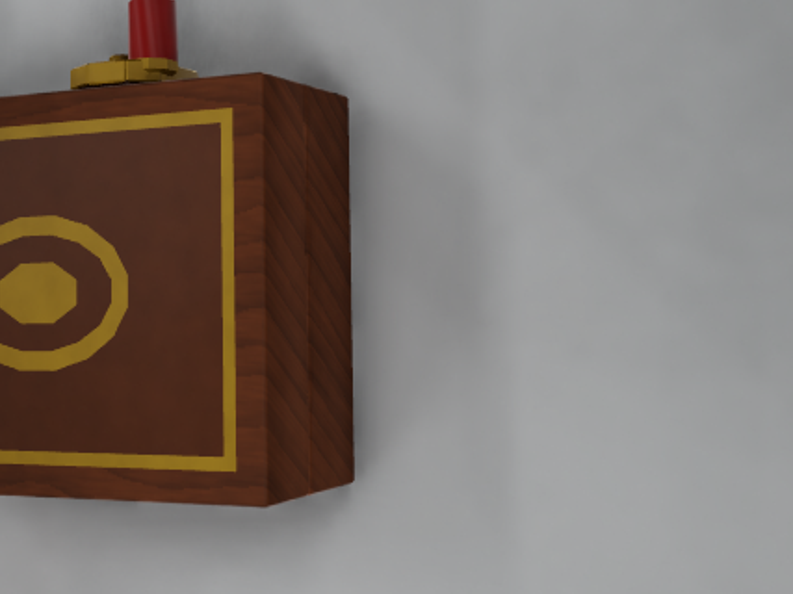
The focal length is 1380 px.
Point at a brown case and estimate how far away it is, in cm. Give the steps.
Pixel: (25, 301)
Edges: (97, 498), (101, 61)
Size in pixels = √((101 − 97)² + (498 − 61)²) = 437 px
Physical size ≈ 6.6 cm
Depth = focal length × physical size / size in pixels = 1380 × 6.6 / 437 = 20.8 cm
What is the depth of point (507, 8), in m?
0.213
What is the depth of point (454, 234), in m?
0.215
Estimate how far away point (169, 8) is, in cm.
21.1
